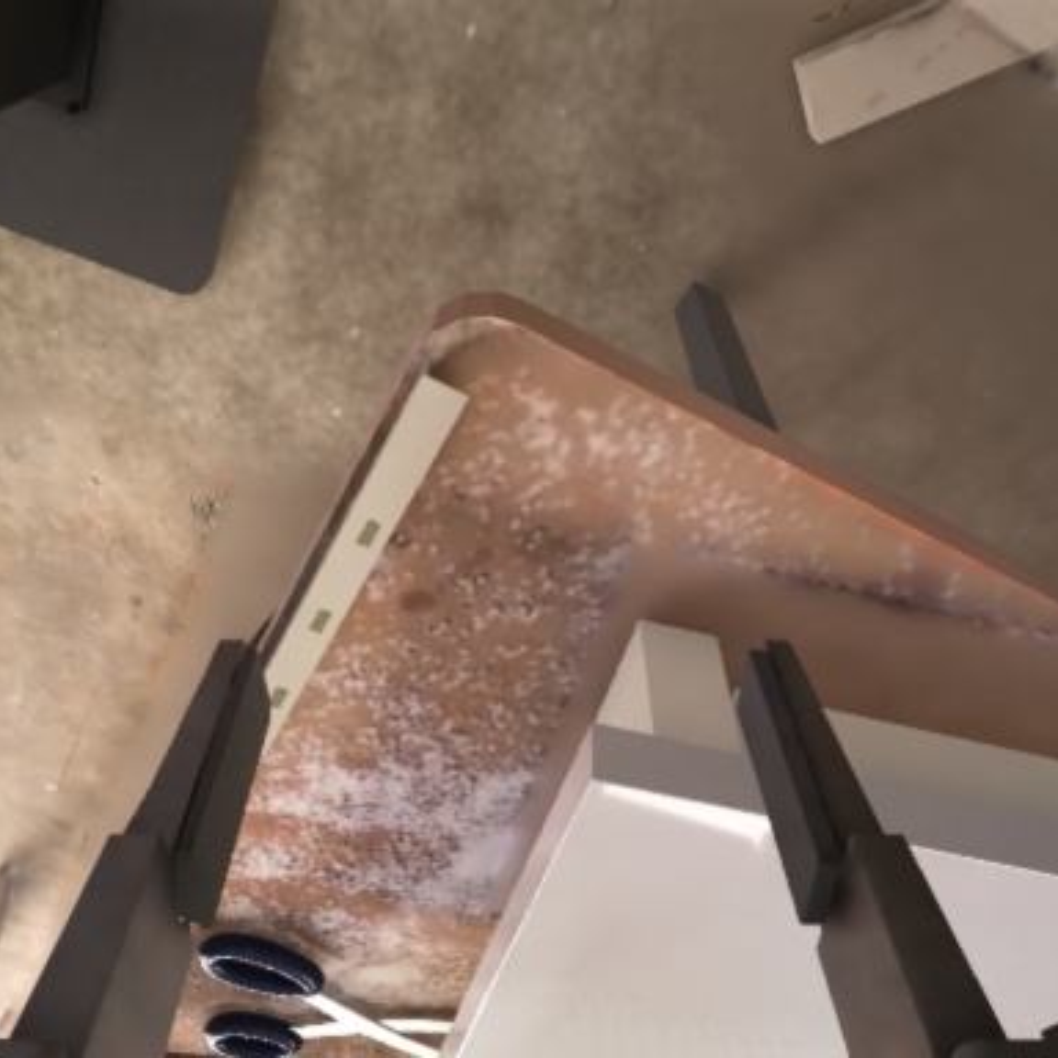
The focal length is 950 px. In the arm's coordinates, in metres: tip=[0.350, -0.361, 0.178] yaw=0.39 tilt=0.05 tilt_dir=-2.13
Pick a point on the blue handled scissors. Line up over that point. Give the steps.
Blue handled scissors: pixel (282, 1042)
Going straight down, the gripper lands at: (519, 390)
Gap right in the picture ≈ -0.102 m
Gap up in the picture ≈ -0.320 m
Picture right, in the arm's axes = (cos(yaw), sin(yaw)) = (cos(0.39), sin(0.39)) = (0.925, 0.380)
Picture up, in the arm's axes = (-sin(yaw), cos(yaw)) = (-0.380, 0.925)
Move = gap right × picture right + gap up × picture up = -0.102 × (0.925, 0.380) + (-0.320) × (-0.380, 0.925) = (0.027, -0.335) m
Goal = tip + move = (0.350, -0.361) + (0.027, -0.335) = (0.377, -0.696) m
Distance to move = √(0.027² + (-0.335)²) = 0.336 m
Already lined up (within 0.02 m)? 0.336 ≥ 0.02, so no
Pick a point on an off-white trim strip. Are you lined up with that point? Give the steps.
Off-white trim strip: pixel (304, 640)
Going straight down, the gripper lands at: (519, 390)
Gap right in the picture ≈ -0.064 m
Gap up in the picture ≈ -0.083 m
Picture right, in the arm's axes = (cos(yaw), sin(yaw)) = (cos(0.39), sin(0.39)) = (0.925, 0.380)
Picture up, in the arm's axes = (-sin(yaw), cos(yaw)) = (-0.380, 0.925)
Move = gap right × picture right + gap up × picture up = -0.064 × (0.925, 0.380) + (-0.083) × (-0.380, 0.925) = (-0.028, -0.101) m
Goal = tip + move = (0.350, -0.361) + (-0.028, -0.101) = (0.322, -0.462) m
Distance to move = √((-0.028)² + (-0.101)²) = 0.105 m
Lined up (within 0.02 m)? 0.105 ≥ 0.02, so no
